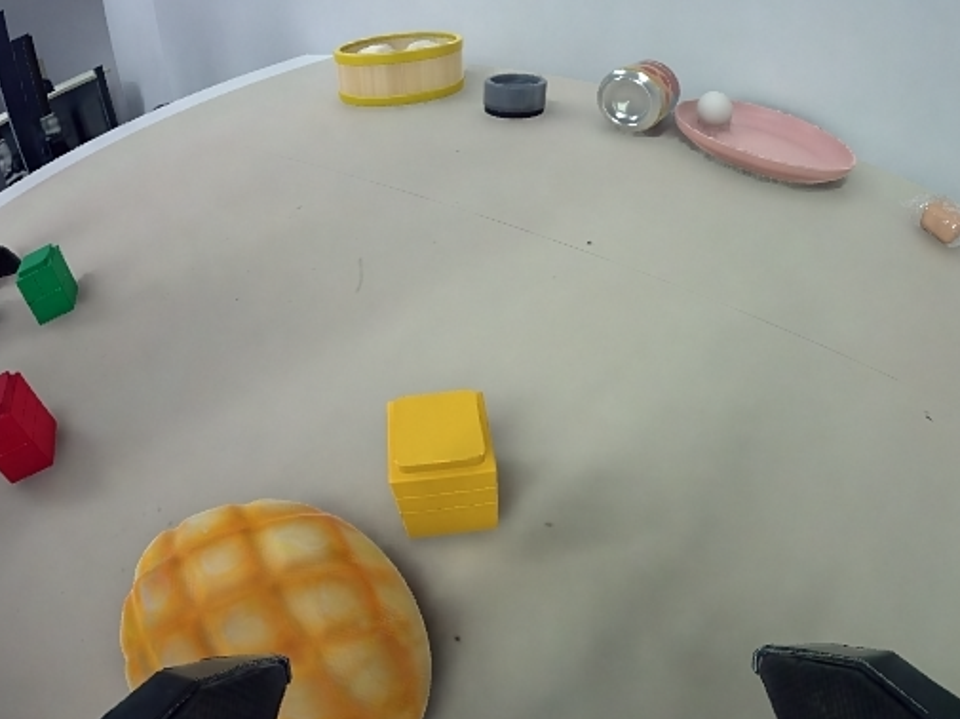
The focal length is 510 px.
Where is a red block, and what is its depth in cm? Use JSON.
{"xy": [19, 411], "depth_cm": 15.8}
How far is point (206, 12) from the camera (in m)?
1.019
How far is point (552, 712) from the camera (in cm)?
11.9
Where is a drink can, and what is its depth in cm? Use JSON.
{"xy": [635, 94], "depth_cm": 43.8}
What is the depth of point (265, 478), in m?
0.181
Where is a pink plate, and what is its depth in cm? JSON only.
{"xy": [784, 151], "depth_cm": 44.8}
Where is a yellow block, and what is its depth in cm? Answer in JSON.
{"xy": [443, 440], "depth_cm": 14.6}
